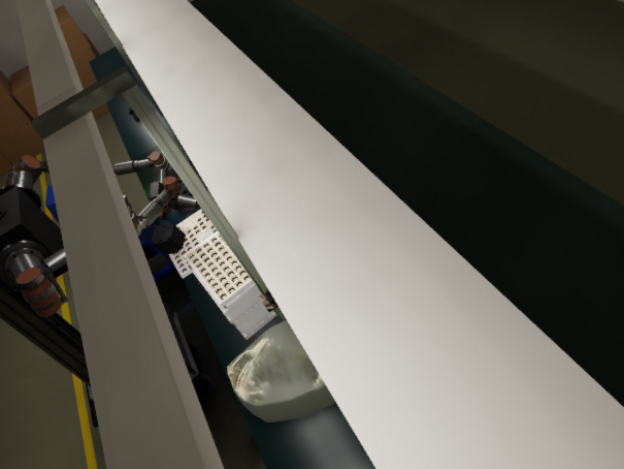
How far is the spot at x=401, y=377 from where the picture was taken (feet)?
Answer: ~4 feet
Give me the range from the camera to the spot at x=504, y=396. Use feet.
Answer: ~4 feet
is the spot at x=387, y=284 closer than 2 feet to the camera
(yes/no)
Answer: No
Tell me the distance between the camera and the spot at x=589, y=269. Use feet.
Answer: ~6 feet
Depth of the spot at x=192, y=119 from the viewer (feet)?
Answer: ~8 feet
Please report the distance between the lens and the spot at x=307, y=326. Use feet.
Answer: ~5 feet
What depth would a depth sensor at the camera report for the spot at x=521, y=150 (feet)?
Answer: ~8 feet
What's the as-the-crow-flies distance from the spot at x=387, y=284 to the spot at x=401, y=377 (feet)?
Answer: ~1 foot
